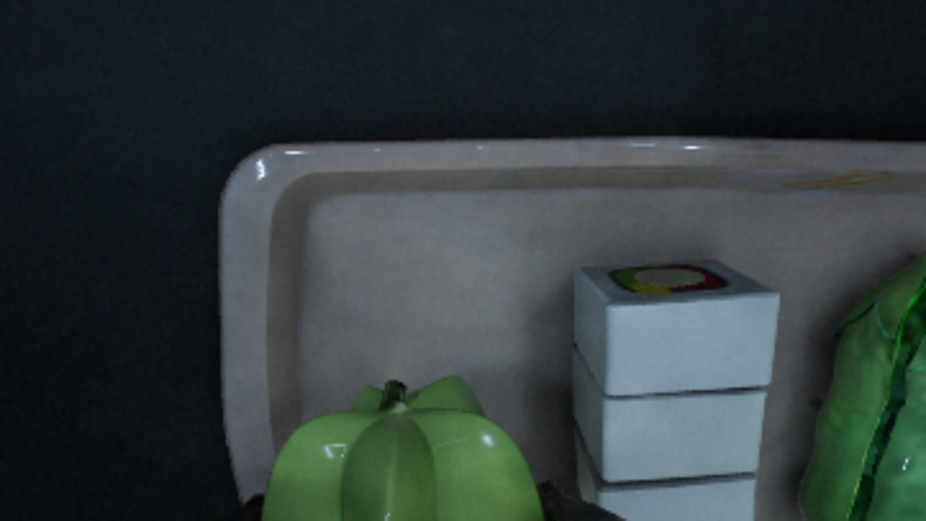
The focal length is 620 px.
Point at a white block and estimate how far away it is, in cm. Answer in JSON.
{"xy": [696, 419], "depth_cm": 13.9}
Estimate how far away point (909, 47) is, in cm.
15.1
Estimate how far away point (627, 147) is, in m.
0.15
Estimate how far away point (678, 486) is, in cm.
14.5
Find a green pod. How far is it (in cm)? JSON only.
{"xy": [837, 458], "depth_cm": 16.4}
